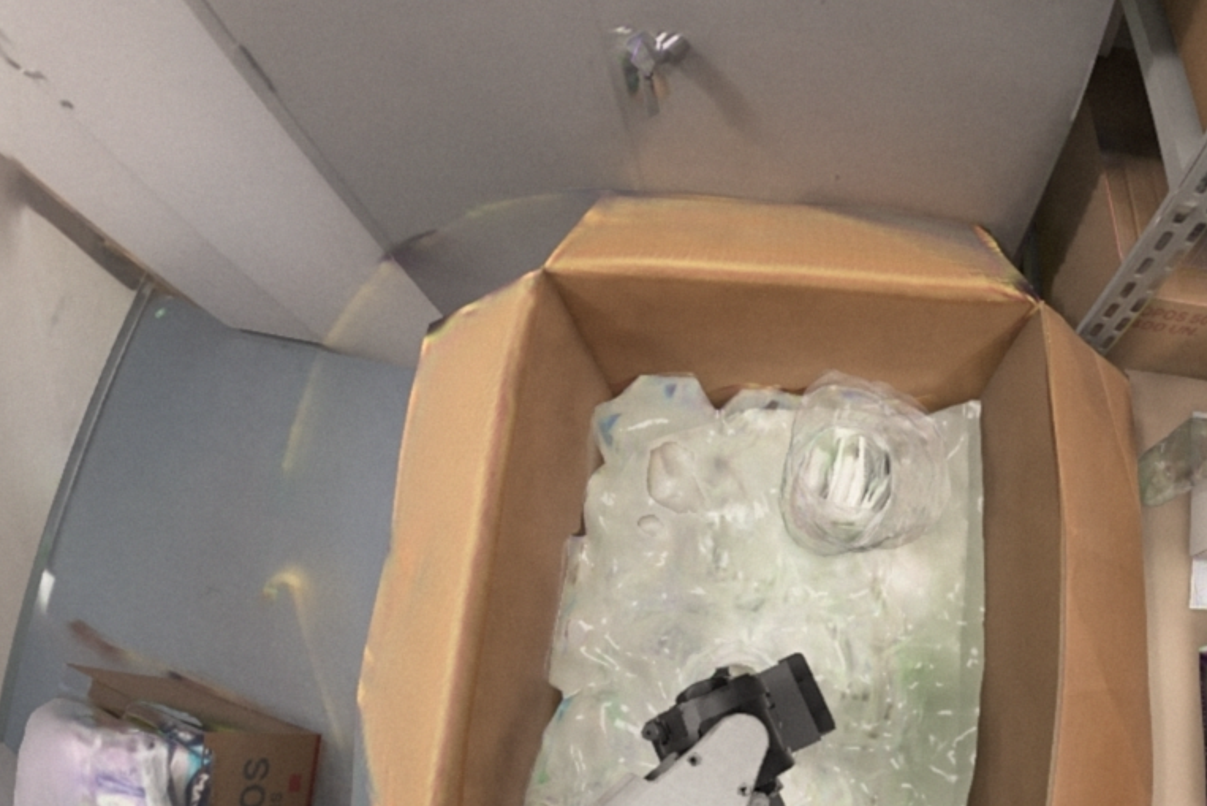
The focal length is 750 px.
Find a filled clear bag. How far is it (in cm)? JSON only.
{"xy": [826, 483], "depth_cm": 66.0}
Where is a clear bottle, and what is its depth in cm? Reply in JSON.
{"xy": [1163, 480], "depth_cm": 58.1}
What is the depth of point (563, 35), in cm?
62.2
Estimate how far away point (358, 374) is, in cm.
174.2
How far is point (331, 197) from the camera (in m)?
1.005
